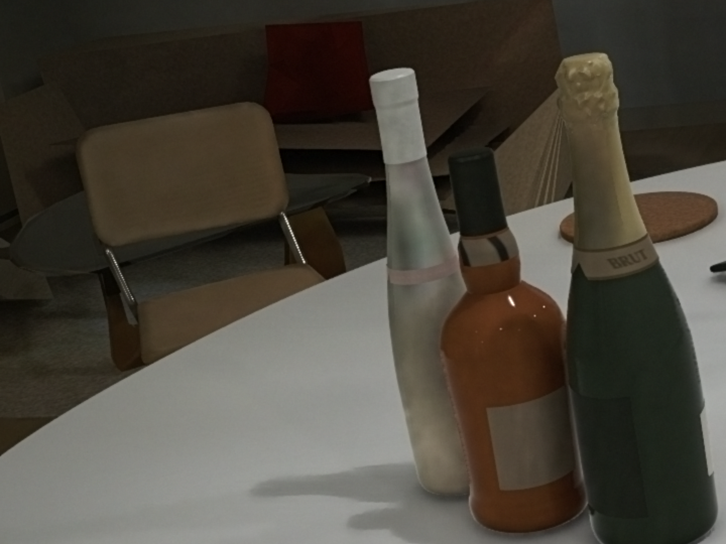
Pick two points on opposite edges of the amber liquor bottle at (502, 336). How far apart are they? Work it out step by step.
True size ≈ 26.1 cm
Edge pixels: (480, 147), (526, 532)
Size in pixels = √((526 − 480)² + (532 − 147)²) = 388 px
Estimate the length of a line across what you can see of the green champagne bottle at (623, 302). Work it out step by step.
True size ≈ 6.9 cm
Edge pixels: (566, 312), (676, 294)
Size in pixels = √((676 − 566)² + (312 − 294)²) = 111 px
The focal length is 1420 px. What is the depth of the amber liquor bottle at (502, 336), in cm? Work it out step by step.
Depth = focal length × true size / size in pixels = 1420 × 26.1 / 388 = 95.5 cm
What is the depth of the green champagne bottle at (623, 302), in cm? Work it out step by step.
Depth = focal length × true size / size in pixels = 1420 × 6.9 / 111 = 88.3 cm
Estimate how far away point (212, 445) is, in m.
1.203
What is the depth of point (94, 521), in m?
1.098
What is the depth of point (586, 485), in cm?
92.7
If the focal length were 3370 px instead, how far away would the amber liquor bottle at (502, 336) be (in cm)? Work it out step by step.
Depth = focal length × true size / size in pixels = 3370 × 26.1 / 388 = 226.7 cm
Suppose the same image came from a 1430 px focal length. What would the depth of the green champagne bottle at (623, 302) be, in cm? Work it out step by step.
Depth = focal length × true size / size in pixels = 1430 × 6.9 / 111 = 88.9 cm
